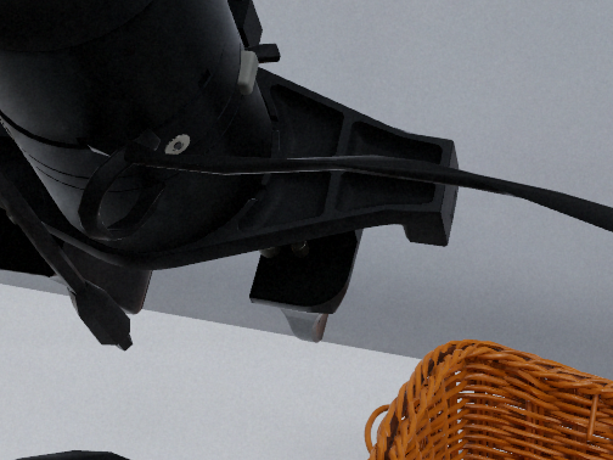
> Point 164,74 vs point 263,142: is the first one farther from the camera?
no
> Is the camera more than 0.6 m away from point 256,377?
yes
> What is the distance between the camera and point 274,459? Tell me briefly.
Somewhere near 0.954 m.
